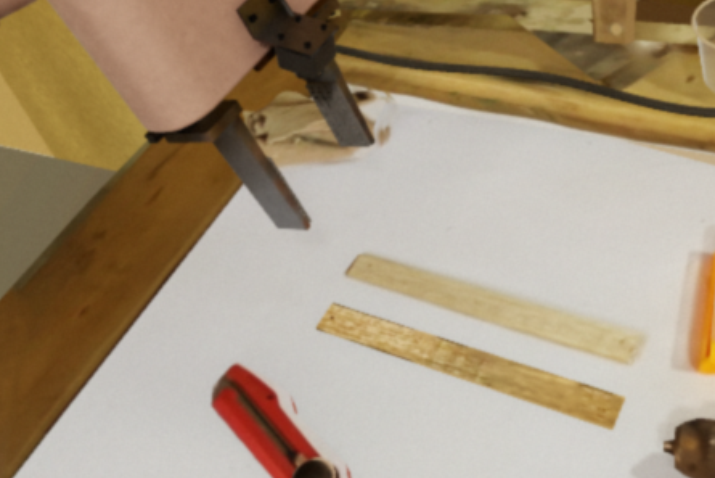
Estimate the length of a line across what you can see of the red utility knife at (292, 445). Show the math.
Real size ≈ 3.5 cm
Endpoints: (265, 469), (312, 429)
Apparent size = √((312 - 265)² + (469 - 429)²) = 62 px
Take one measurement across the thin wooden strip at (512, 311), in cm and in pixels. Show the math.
Real size ≈ 20.8 cm
Endpoints: (353, 262), (639, 350)
Apparent size = √((639 - 353)² + (350 - 262)²) = 299 px
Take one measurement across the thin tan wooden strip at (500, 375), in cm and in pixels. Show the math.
Real size ≈ 20.6 cm
Endpoints: (321, 317), (618, 413)
Apparent size = √((618 - 321)² + (413 - 317)²) = 312 px
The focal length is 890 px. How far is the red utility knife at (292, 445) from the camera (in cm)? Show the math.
Distance from the camera = focal length · real size / apparent size = 890 · 3.5 / 62 = 50.2 cm
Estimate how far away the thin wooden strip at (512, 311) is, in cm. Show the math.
Distance from the camera = focal length · real size / apparent size = 890 · 20.8 / 299 = 61.9 cm
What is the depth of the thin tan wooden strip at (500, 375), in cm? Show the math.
Distance from the camera = focal length · real size / apparent size = 890 · 20.6 / 312 = 58.8 cm
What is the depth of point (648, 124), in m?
0.664
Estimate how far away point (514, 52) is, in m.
0.754
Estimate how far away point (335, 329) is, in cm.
59.7
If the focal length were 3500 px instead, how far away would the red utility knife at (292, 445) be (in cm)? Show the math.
Distance from the camera = focal length · real size / apparent size = 3500 · 3.5 / 62 = 197.6 cm
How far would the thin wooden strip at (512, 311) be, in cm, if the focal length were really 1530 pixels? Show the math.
Distance from the camera = focal length · real size / apparent size = 1530 · 20.8 / 299 = 106.4 cm
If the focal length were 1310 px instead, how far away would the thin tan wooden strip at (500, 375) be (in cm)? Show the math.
Distance from the camera = focal length · real size / apparent size = 1310 · 20.6 / 312 = 86.5 cm
